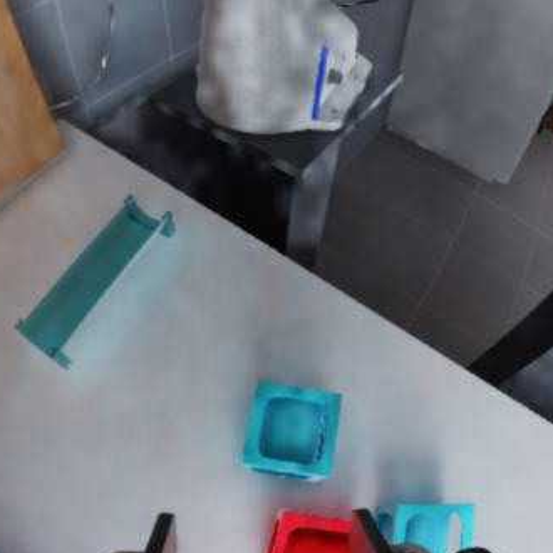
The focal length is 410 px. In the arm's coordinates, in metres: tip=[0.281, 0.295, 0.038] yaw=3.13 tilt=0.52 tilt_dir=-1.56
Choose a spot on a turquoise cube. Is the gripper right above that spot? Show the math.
Turquoise cube: pixel (292, 434)
Going straight down, the gripper lands at: (259, 518)
Offset right in the image ≈ 0.017 m
Offset up in the image ≈ 0.045 m
Image right, in the arm's axes = (cos(yaw), sin(yaw)) = (cos(3.13), sin(3.13)) = (-1.000, 0.012)
Image up, in the arm's axes = (-sin(yaw), cos(yaw)) = (-0.012, -1.000)
Move = offset right × image right + offset up × image up = 0.017 × (-1.000, 0.012) + 0.045 × (-0.012, -1.000) = (-0.018, -0.045) m
Goal = tip + move = (0.281, 0.295) + (-0.018, -0.045) = (0.263, 0.250) m
Distance to move = √((-0.018)² + (-0.045)²) = 0.048 m
Lined up (within 0.02 m)? 0.048 ≥ 0.02, so no
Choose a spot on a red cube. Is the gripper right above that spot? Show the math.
Red cube: pixel (314, 538)
Going straight down, the gripper lands at: (259, 518)
Offset right in the image ≈ 0.026 m
Offset up in the image ≈ -0.011 m
Image right, in the arm's axes = (cos(yaw), sin(yaw)) = (cos(3.13), sin(3.13)) = (-1.000, 0.012)
Image up, in the arm's axes = (-sin(yaw), cos(yaw)) = (-0.012, -1.000)
Move = offset right × image right + offset up × image up = 0.026 × (-1.000, 0.012) + (-0.011) × (-0.012, -1.000) = (-0.026, 0.011) m
Goal = tip + move = (0.281, 0.295) + (-0.026, 0.011) = (0.255, 0.306) m
Distance to move = √((-0.026)² + 0.011²) = 0.028 m
Lined up (within 0.02 m)? 0.028 ≥ 0.02, so no
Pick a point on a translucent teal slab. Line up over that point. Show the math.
Translucent teal slab: pixel (129, 237)
Going straight down, the gripper lands at: (259, 518)
Offset right in the image ≈ -0.097 m
Offset up in the image ≈ 0.200 m
Image right, in the arm's axes = (cos(yaw), sin(yaw)) = (cos(3.13), sin(3.13)) = (-1.000, 0.012)
Image up, in the arm's axes = (-sin(yaw), cos(yaw)) = (-0.012, -1.000)
Move = offset right × image right + offset up × image up = -0.097 × (-1.000, 0.012) + 0.200 × (-0.012, -1.000) = (0.095, -0.201) m
Goal = tip + move = (0.281, 0.295) + (0.095, -0.201) = (0.376, 0.094) m
Distance to move = √(0.095² + (-0.201)²) = 0.222 m
Lined up already (within 0.02 m)? 0.222 ≥ 0.02, so no
